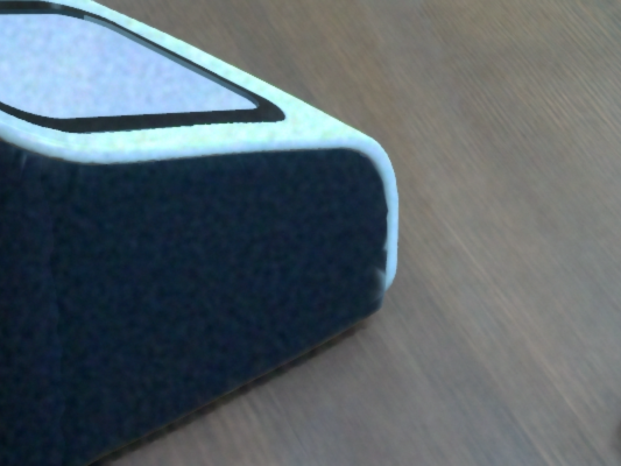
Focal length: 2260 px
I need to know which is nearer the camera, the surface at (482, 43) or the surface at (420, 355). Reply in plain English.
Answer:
Depth-wise, of the surface at (482, 43) and the surface at (420, 355), the nearer is the surface at (420, 355).
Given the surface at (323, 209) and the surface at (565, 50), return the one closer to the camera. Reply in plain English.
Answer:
In this photo, of the surface at (323, 209) and the surface at (565, 50), the one closer to the camera is the surface at (323, 209).
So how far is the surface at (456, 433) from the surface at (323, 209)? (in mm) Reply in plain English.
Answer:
From the surface at (456, 433) to the surface at (323, 209) it is 58 mm.
